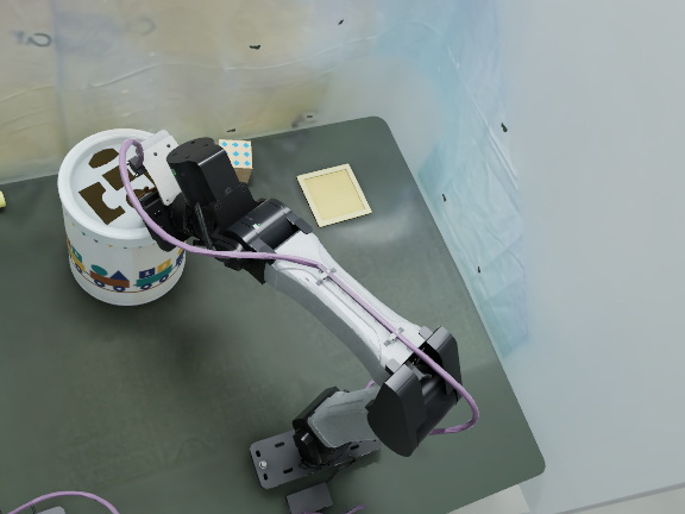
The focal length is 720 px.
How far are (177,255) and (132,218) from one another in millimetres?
130

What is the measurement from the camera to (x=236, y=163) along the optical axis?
126.5cm

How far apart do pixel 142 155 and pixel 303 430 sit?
42.7 centimetres

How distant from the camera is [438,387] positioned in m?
0.77

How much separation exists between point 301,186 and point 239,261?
58.4cm

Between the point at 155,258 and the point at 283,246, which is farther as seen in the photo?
the point at 155,258

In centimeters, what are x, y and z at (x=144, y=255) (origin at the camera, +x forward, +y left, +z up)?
(103.9, 28.2, 0.3)

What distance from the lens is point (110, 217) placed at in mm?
1214

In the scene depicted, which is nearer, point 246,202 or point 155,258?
point 246,202

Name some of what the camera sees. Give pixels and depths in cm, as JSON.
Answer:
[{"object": "puzzle board", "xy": [337, 183], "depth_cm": 136.3}, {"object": "white shape sorter", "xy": [132, 230], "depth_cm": 98.2}]

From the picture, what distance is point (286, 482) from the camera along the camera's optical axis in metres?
1.07

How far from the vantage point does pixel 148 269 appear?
1.08 meters

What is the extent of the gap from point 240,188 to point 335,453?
448 mm

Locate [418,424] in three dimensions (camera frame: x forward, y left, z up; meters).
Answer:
(0.738, -0.077, -0.171)

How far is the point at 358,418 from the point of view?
854 mm

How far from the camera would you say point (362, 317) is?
2.416 feet

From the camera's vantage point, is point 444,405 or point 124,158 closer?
point 124,158

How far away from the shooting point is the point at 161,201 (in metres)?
0.89
